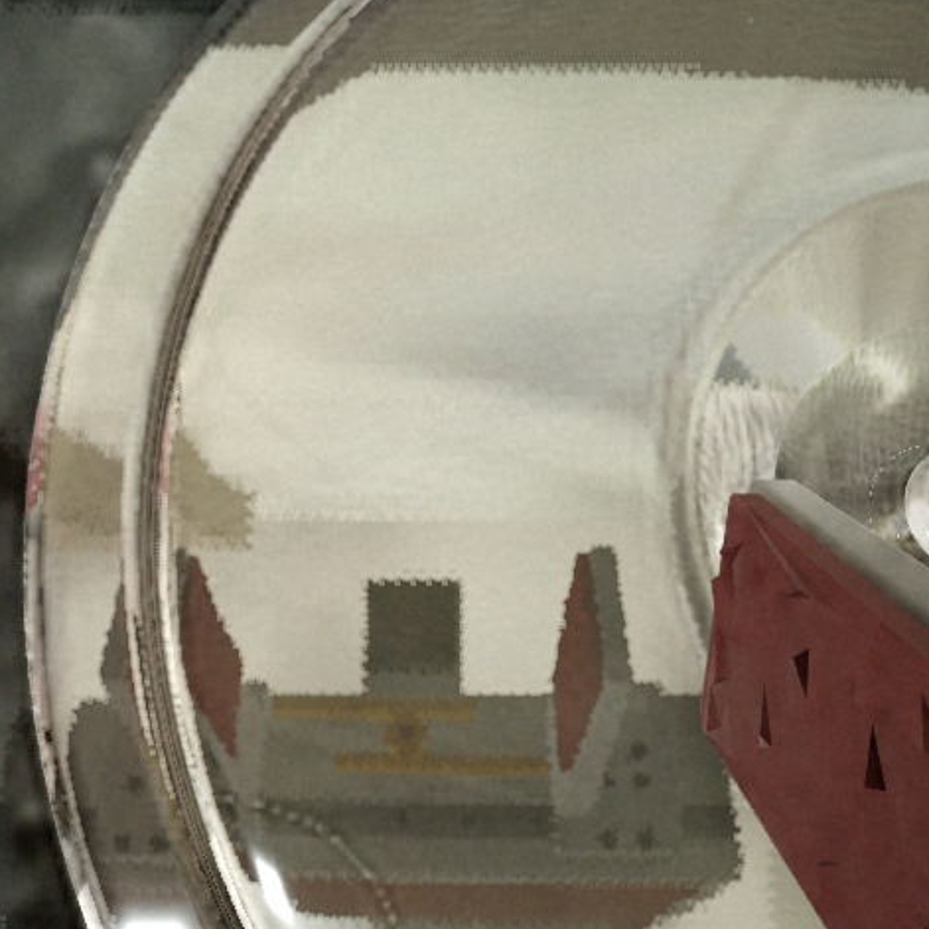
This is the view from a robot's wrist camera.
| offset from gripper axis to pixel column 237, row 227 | 1.3 cm left, then 2.7 cm up |
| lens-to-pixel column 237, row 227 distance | 11.6 cm |
